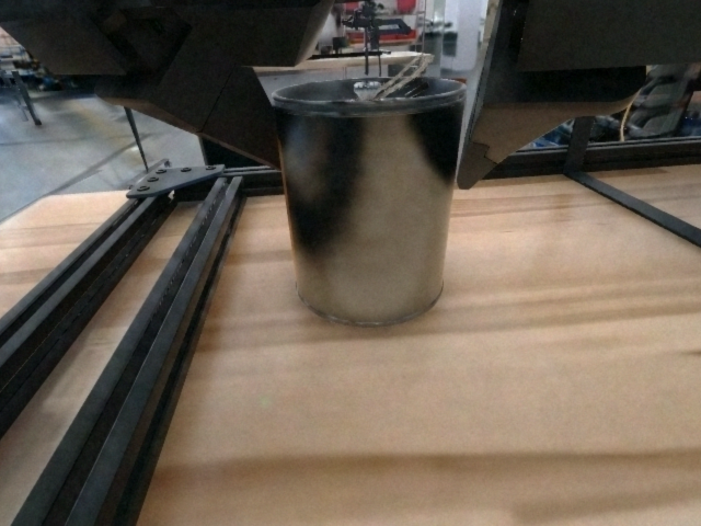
How far is the black metal rack located at 573,160 away from point 39,390? (Unit: m) -> 0.379m.
Pick the nearer of the black metal rack located at 573,160 and point 177,59. -> Point 177,59.
What distance separates point 653,349 from the camera? (Unit: m) -> 0.148m.
Assess if the metal can located at 357,273 is at a larger distance from the camera than point 229,475. -> Yes.
